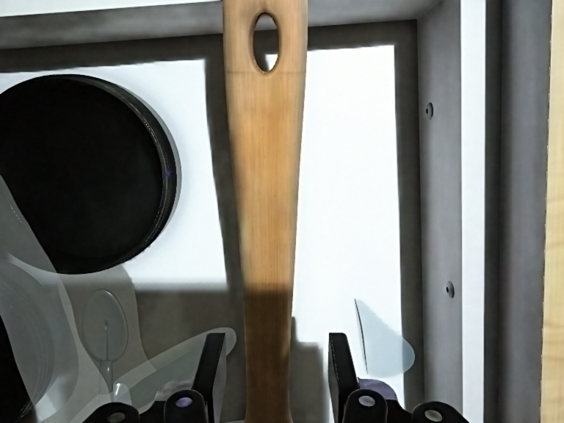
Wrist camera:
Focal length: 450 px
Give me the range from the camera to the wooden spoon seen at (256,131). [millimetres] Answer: approximately 169 millimetres
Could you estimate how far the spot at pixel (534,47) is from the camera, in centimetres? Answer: approximately 15.3 centimetres
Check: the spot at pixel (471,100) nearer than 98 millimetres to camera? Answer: no
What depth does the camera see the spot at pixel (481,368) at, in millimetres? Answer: approximately 197 millimetres
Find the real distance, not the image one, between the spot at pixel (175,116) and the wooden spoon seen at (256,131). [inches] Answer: approximately 3.0 inches
